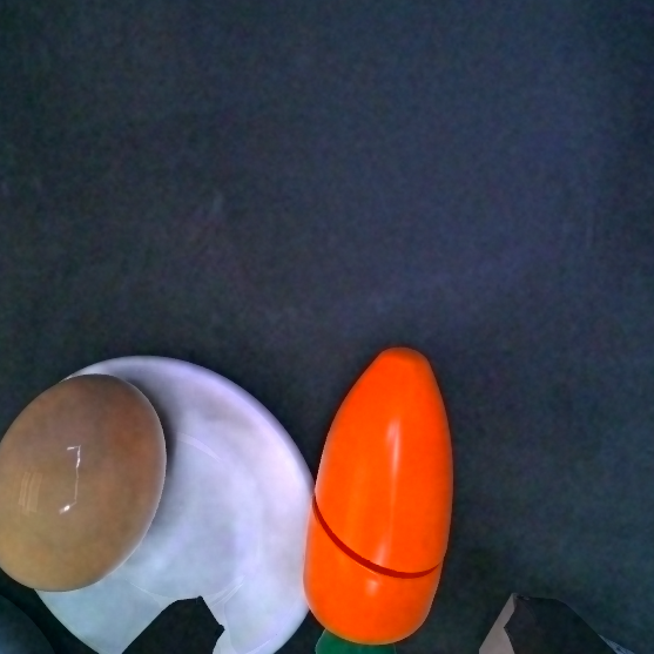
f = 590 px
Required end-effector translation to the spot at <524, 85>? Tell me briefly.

I'd say 4.0 cm to the right, 8.8 cm up and 7.3 cm forward.

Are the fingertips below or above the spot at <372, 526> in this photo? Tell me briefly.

The fingertips appear below the spot at <372, 526> in the photo.

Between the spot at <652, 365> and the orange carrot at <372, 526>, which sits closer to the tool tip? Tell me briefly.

The orange carrot at <372, 526> is closer.

